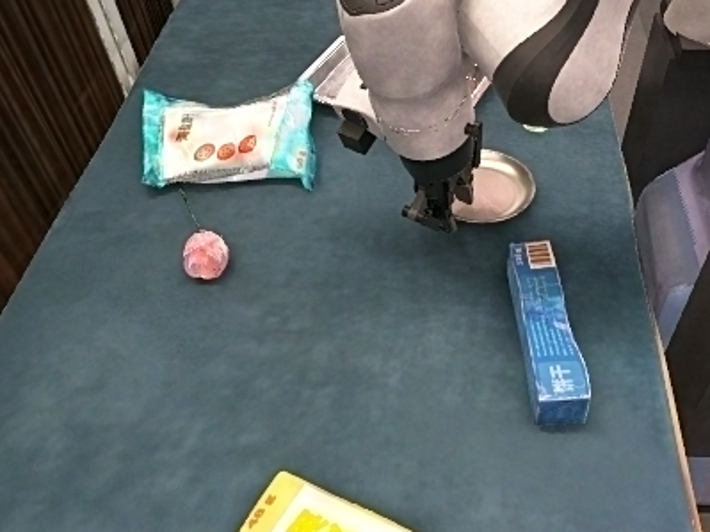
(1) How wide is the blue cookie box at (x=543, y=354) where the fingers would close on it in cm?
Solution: 5.1 centimeters
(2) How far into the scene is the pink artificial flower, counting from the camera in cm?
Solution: 73.1 centimeters
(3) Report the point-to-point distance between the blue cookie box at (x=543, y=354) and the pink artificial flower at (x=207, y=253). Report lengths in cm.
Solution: 36.7 centimeters
